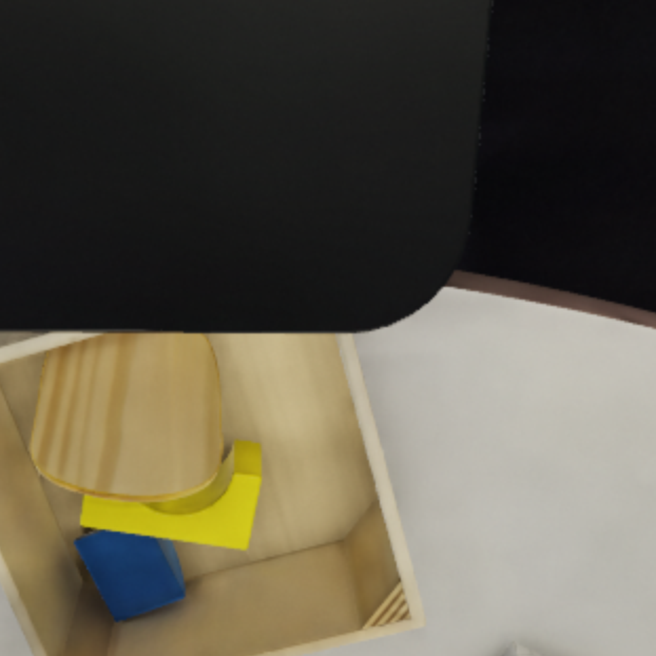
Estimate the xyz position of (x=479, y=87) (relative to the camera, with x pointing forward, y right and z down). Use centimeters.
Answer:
(16.8, 2.5, -4.1)

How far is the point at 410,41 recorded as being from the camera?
16.5cm

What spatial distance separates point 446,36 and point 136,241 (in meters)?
0.064

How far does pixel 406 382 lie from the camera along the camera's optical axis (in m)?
0.347

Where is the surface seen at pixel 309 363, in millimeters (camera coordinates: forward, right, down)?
(338, -7, 13)

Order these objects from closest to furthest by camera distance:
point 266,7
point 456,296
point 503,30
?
point 266,7 → point 456,296 → point 503,30

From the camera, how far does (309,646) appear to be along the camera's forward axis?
0.307m

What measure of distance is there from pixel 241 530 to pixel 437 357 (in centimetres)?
9.5

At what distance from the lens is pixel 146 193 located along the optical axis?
0.169 metres

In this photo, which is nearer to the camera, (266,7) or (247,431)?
(266,7)

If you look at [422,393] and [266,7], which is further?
[422,393]

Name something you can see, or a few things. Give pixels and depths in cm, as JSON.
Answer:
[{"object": "blue block", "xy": [140, 576], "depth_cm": 34.0}]

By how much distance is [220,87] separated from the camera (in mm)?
165

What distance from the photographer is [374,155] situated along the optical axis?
170 mm

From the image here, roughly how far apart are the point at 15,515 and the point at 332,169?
0.649ft

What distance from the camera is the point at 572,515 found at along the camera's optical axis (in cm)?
37.0

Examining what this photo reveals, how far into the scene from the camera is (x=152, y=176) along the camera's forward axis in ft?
0.553

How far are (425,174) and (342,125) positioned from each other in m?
0.017
